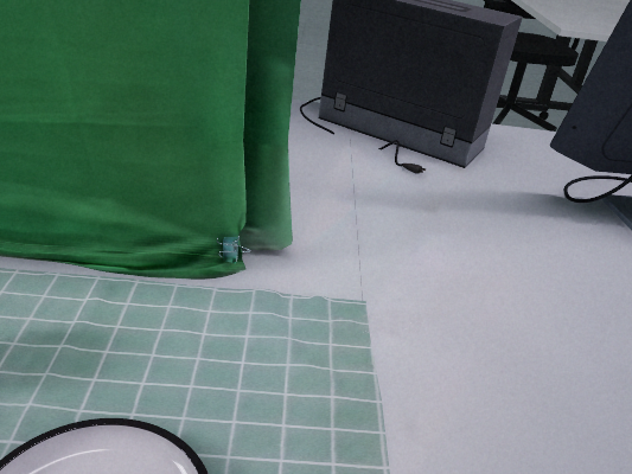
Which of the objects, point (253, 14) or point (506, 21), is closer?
point (253, 14)

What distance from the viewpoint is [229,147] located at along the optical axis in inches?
26.02

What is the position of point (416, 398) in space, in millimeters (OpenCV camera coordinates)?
(105, 168, 605)

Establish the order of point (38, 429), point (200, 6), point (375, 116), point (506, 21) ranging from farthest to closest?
point (375, 116) → point (506, 21) → point (200, 6) → point (38, 429)

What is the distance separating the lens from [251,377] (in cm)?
60.4

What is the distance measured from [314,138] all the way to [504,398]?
2.174 ft

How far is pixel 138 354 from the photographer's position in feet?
2.011

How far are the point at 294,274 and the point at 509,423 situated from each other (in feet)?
1.032

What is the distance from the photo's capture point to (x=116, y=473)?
490 mm

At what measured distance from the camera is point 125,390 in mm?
573

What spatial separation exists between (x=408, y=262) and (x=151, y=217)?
1.144 ft

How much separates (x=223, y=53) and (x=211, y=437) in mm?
377

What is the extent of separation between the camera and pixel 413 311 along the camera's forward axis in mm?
724

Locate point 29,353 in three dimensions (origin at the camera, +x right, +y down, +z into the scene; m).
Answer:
(-0.291, 0.118, 0.598)

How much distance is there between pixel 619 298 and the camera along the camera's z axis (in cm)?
79.8

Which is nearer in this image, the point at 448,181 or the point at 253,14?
the point at 253,14

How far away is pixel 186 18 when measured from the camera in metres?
0.581
